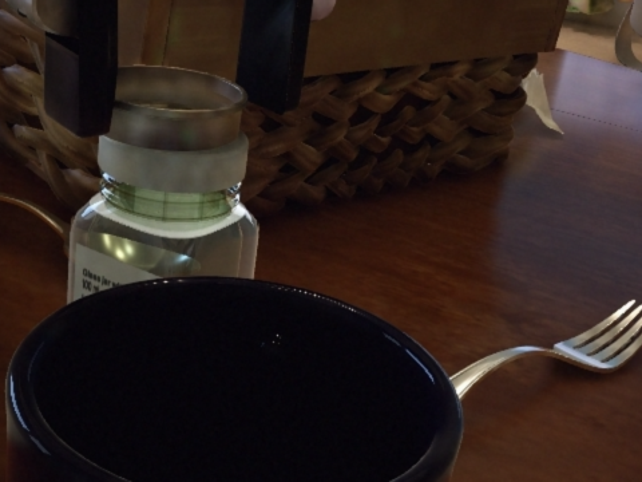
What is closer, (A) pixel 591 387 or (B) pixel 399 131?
(A) pixel 591 387

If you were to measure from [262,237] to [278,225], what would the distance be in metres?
0.019

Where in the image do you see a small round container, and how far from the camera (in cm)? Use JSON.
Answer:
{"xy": [179, 93], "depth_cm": 29.7}

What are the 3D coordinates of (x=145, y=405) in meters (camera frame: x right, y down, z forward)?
(-0.038, 0.036, 0.222)

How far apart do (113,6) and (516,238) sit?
1.087 ft

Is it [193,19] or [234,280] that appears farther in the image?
[193,19]

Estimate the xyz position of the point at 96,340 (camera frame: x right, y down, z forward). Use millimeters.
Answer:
(-45, 20, 205)

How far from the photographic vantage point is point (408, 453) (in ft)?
0.667

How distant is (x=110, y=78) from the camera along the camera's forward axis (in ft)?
0.807

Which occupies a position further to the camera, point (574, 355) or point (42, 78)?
point (42, 78)

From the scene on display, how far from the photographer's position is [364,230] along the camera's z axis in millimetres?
511

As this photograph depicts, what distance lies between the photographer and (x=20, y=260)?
0.429 metres

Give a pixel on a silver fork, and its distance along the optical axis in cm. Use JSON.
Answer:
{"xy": [488, 366], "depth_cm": 36.4}

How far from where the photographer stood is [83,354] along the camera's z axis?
20.2 cm

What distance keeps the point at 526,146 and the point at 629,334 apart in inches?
11.08

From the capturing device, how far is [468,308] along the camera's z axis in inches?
17.52

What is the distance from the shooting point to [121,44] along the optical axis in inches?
16.36

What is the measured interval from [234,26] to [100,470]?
30.7 centimetres

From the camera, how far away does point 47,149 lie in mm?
481
